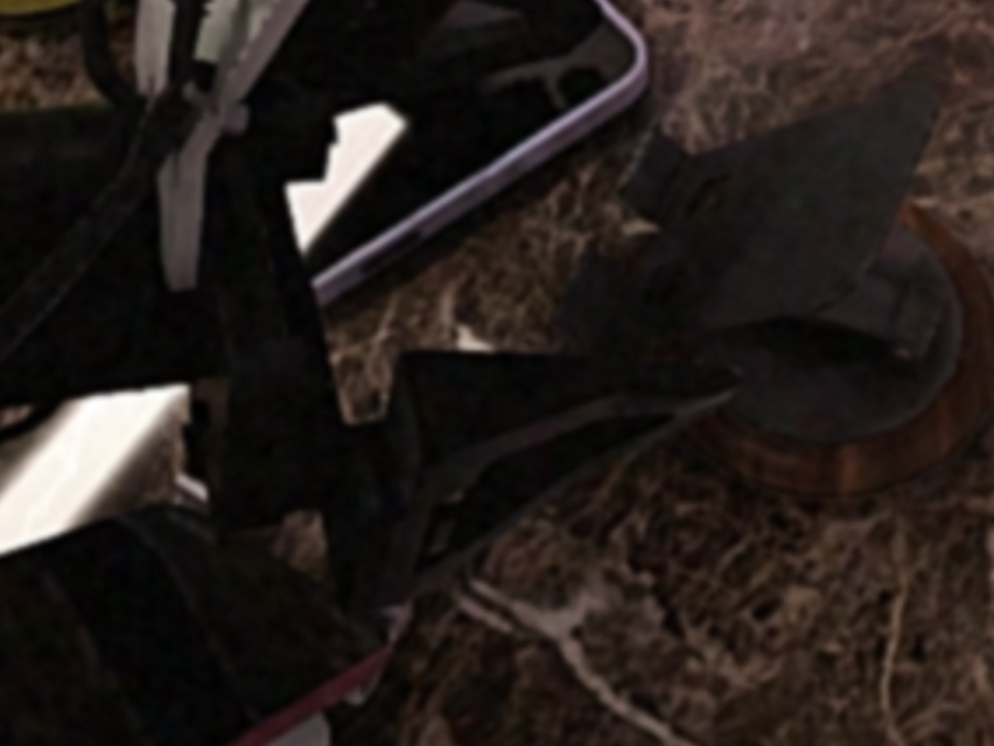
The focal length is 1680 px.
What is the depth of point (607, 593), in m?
0.41
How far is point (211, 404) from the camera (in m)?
0.31
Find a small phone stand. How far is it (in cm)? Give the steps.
Pixel: (859, 334)
Endpoints: (567, 336), (990, 277)
Apparent span = sqrt((990 - 567)^2 + (336 - 277)^2) = 427 px
Physical span ≈ 11.3 cm
Depth = focal length * physical span / apparent span = 1680 * 11.3 / 427 = 44.5 cm
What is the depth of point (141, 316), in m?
0.30
